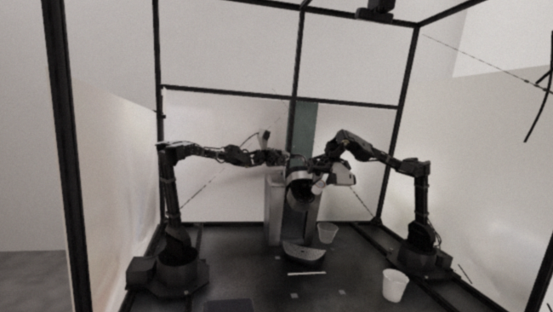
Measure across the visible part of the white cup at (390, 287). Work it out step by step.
Actual span ≈ 10.0 cm
Edge pixels: (386, 298), (398, 271)
Span in pixels = √((398 - 386)² + (298 - 271)²) = 30 px
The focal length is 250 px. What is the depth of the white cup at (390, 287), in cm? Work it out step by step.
Distance = focal length × actual span / span in pixels = 250 × 10.0 / 30 = 83.3 cm
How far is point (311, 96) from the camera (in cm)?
228.6
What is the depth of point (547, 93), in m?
0.706
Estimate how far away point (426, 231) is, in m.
0.942
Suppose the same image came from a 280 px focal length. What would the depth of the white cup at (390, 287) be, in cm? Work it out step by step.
Distance = focal length × actual span / span in pixels = 280 × 10.0 / 30 = 93.3 cm
